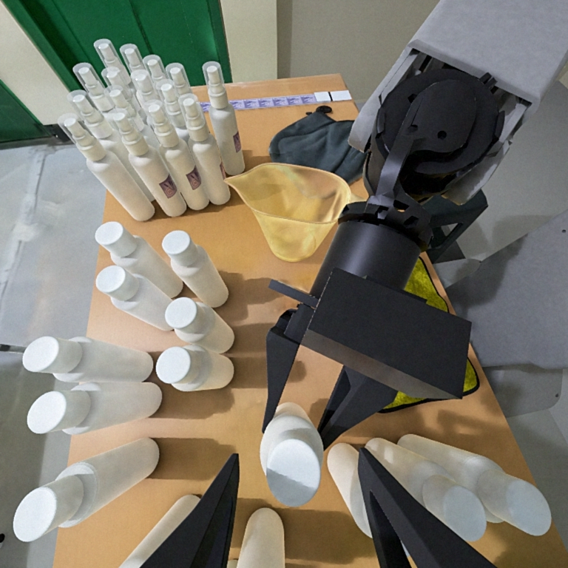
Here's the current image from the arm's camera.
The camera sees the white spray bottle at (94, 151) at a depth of 27.4 cm.
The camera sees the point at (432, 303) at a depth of 30.8 cm.
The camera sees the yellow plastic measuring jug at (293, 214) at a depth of 36.0 cm.
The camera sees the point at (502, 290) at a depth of 37.9 cm.
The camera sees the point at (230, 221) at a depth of 38.3 cm.
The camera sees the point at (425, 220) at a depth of 12.6 cm.
